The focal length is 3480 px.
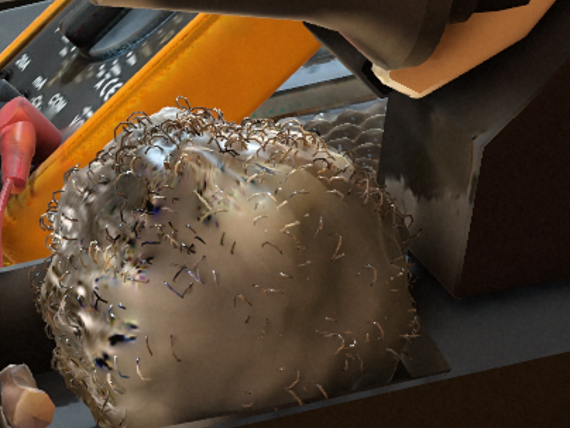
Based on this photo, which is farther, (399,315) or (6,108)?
(6,108)

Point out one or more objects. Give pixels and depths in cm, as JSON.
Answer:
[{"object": "small pinkish-orange stub", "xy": [31, 408], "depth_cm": 48.3}, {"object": "soldering tip cleaner", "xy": [155, 253], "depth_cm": 49.2}]

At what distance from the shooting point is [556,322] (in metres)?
0.502

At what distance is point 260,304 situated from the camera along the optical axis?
48.5 centimetres

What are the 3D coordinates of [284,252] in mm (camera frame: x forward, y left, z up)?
(486, 0, -5)

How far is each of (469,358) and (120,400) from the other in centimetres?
5.0

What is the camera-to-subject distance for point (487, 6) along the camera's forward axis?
0.508 meters

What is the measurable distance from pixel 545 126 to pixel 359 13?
0.032 m

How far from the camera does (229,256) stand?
48.8 cm

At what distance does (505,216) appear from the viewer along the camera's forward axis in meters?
0.507

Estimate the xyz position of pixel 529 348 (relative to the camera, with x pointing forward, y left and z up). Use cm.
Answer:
(49.5, -3.5, -1.9)

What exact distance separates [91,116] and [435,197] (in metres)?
0.299

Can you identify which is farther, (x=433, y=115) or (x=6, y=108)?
(x=6, y=108)

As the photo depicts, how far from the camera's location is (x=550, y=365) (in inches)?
19.39

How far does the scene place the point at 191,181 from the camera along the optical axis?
49.4 centimetres

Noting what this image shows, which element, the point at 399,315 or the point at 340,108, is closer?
the point at 399,315

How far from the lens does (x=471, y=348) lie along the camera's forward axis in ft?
1.632

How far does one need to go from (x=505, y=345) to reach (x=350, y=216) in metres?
0.029
